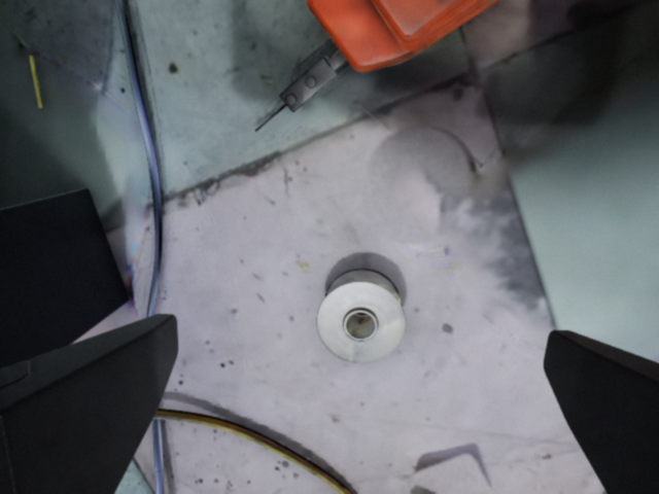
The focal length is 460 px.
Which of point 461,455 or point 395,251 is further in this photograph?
point 461,455

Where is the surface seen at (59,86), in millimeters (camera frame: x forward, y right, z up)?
(266, -155, 92)

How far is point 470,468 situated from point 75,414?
297mm

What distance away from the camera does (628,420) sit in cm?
8.2

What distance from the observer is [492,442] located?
0.300m

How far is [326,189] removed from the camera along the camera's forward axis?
0.878 ft

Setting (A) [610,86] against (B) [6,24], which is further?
(B) [6,24]

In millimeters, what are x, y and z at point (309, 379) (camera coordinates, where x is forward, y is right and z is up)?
(301, -13, -86)

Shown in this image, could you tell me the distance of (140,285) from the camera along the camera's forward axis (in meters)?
0.294

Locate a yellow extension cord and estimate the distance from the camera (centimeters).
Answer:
[310, 467], 30.7 centimeters

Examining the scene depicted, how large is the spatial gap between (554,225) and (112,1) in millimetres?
272

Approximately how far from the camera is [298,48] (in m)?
0.247

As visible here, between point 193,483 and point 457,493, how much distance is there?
186mm

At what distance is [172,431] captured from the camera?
0.323 metres

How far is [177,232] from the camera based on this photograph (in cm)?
28.3

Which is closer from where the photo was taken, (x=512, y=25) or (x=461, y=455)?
(x=512, y=25)

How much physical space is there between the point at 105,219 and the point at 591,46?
0.288 metres

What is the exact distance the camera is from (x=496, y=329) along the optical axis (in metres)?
0.279

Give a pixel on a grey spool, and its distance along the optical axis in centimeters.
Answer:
(346, 324), 25.5 centimeters
